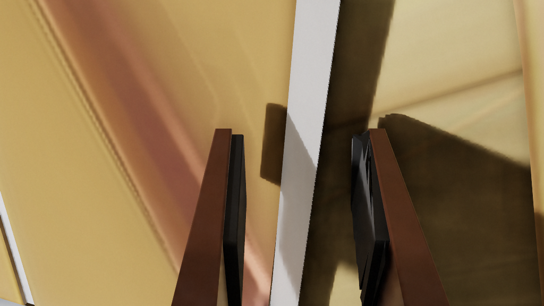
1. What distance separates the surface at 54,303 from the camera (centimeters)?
24.3 cm
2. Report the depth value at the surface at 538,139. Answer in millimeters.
115 mm
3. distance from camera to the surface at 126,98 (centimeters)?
16.9 cm
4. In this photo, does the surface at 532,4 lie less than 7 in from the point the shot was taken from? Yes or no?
yes
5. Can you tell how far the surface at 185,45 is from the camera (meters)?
0.153 m
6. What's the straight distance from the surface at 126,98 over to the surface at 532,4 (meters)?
0.114 m
